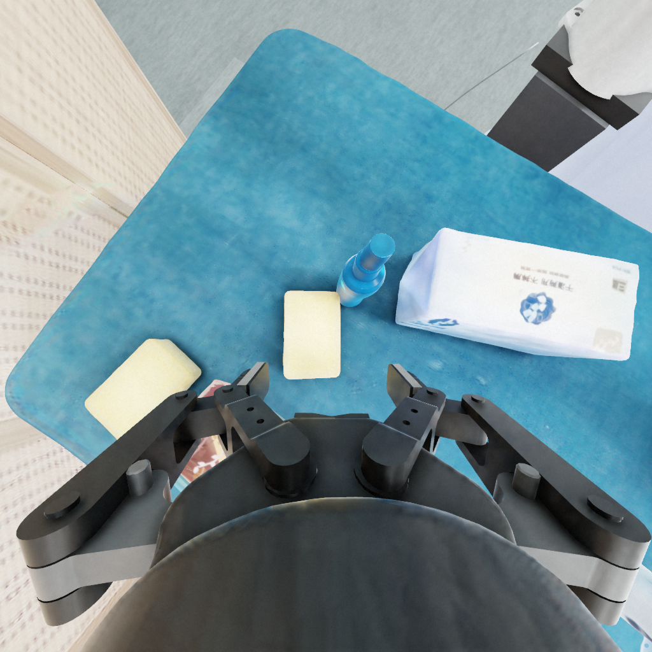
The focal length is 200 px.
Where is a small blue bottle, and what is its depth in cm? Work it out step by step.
Location: (359, 283)
Edges: (342, 269), (374, 292)
Apparent span = √((374 − 342)² + (292 − 269)²) = 39 px
Actual span ≈ 3.7 cm
Depth = focal length × actual span / apparent span = 200 × 3.7 / 39 = 19.0 cm
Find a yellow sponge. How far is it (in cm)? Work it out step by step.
Location: (311, 354)
Edges: (311, 291), (311, 378)
Apparent span = 378 − 291 = 87 px
Actual span ≈ 10.8 cm
Depth = focal length × actual span / apparent span = 200 × 10.8 / 87 = 24.8 cm
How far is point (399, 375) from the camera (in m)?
0.122
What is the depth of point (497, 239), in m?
0.202
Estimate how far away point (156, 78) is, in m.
1.126
